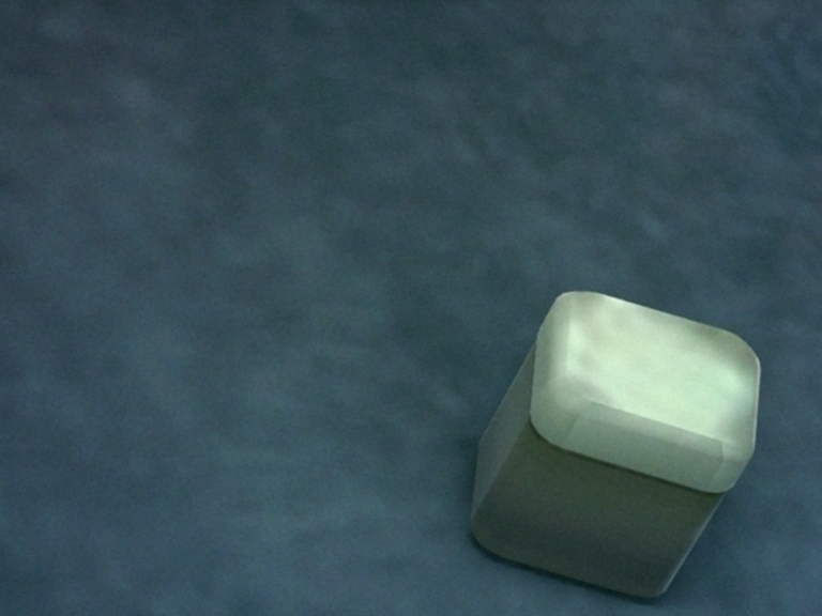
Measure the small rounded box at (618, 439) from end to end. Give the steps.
Real span ≈ 3.9 cm
Edge pixels: (577, 579), (657, 310)
Span in pixels = √((657 − 577)² + (579 − 310)²) = 281 px
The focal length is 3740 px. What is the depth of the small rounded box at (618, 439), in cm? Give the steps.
Distance = focal length × real span / span in pixels = 3740 × 3.9 / 281 = 51.9 cm
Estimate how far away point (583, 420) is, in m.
0.50
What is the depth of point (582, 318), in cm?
51.5
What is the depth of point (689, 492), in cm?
51.3
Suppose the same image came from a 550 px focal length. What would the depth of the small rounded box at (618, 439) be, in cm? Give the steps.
Distance = focal length × real span / span in pixels = 550 × 3.9 / 281 = 7.6 cm
